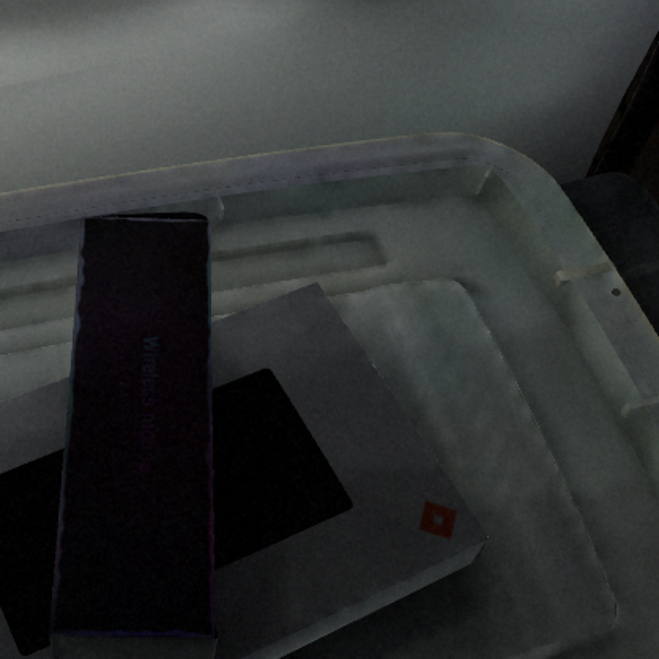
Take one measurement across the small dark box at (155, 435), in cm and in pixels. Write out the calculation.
True size ≈ 3.5 cm
Endpoints: (65, 435), (212, 435)
Apparent size = 212 - 65 = 147 px
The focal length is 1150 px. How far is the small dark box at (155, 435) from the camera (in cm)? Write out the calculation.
Depth = focal length * true size / apparent size = 1150 * 3.5 / 147 = 27.4 cm
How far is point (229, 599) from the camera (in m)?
0.319
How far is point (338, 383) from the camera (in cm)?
36.2
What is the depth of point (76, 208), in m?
0.425
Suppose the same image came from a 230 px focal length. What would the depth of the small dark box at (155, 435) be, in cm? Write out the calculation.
Depth = focal length * true size / apparent size = 230 * 3.5 / 147 = 5.5 cm
